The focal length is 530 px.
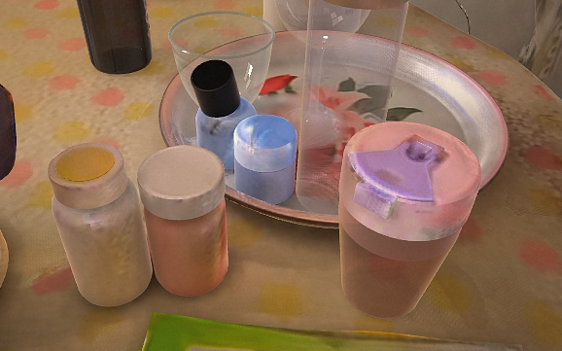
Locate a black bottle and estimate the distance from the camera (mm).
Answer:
(125, 45), 560 mm

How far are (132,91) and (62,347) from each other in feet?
1.000

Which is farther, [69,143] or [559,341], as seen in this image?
[69,143]

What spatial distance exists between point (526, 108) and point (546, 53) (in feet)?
1.277

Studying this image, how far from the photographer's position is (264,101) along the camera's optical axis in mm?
545

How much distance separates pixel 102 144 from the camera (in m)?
0.315

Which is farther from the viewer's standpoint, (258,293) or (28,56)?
(28,56)

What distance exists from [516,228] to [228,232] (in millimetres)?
230

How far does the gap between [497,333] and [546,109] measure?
309 millimetres

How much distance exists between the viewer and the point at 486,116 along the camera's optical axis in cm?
49.7

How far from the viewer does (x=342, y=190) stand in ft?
0.985

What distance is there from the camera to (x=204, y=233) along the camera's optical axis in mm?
323

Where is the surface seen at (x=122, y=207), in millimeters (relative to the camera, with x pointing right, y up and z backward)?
(-93, -19, -307)

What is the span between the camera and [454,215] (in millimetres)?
276

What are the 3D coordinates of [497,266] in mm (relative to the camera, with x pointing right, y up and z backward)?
(160, -67, -389)

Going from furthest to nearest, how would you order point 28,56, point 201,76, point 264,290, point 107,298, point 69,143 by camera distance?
point 28,56, point 69,143, point 201,76, point 264,290, point 107,298

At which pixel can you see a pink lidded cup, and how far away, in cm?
(394,291), 32.0 cm

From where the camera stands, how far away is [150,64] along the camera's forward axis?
604 mm

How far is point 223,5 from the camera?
74.1 cm
